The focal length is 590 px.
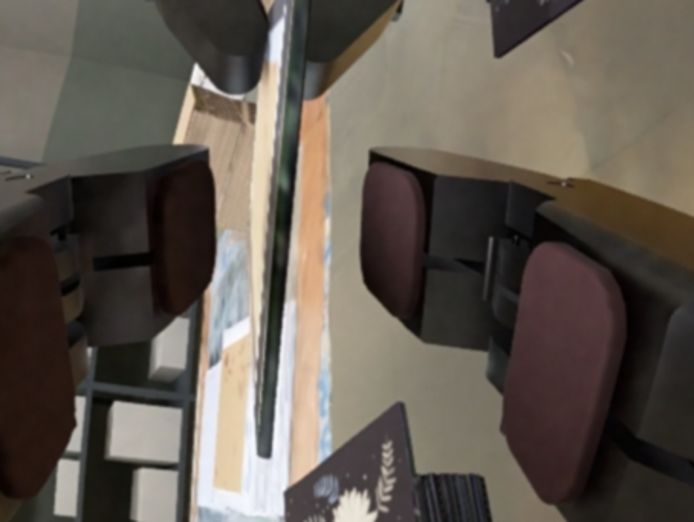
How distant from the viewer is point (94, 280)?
0.101m

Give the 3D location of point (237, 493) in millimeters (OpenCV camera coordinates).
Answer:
(-112, 243, 581)

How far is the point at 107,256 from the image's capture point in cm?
10.5

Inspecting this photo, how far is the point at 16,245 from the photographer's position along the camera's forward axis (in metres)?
0.059

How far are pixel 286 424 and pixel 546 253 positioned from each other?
537 millimetres

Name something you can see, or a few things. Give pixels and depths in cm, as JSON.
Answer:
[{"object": "thin rectangular panel", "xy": [286, 86], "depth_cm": 11.9}]

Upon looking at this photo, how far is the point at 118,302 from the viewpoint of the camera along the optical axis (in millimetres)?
105

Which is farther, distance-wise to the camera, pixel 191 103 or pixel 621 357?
pixel 191 103

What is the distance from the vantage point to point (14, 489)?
0.055m

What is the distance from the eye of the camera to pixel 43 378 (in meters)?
0.064

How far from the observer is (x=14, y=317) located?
0.057 m

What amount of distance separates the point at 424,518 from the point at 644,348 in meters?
0.251

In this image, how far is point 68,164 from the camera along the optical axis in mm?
110

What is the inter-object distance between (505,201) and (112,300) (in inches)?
2.91

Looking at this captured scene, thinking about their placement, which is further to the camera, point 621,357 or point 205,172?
point 205,172

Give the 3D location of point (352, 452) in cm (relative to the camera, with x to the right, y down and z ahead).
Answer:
(0.4, 11.5, 34.5)

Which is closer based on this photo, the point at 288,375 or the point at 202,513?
the point at 288,375

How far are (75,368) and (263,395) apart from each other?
5.7 cm
